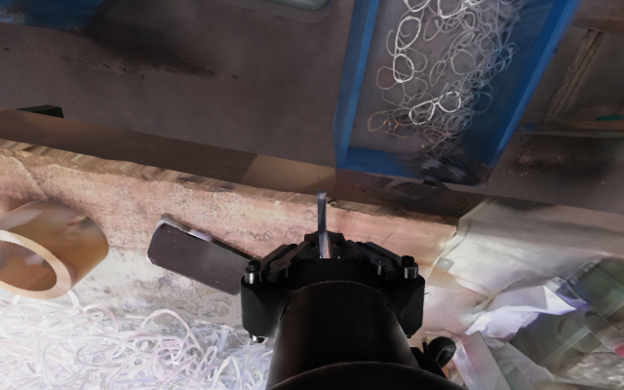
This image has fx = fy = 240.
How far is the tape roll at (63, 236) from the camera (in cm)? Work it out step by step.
True span ≈ 11.0 cm
Opposite edges: (54, 202), (54, 298)
Span in pixels = 298 − 202 = 96 px
Distance = focal length × true span / span in pixels = 240 × 11.0 / 96 = 27.5 cm
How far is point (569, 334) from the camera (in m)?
0.312
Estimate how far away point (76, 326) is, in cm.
31.9
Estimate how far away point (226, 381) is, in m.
0.377
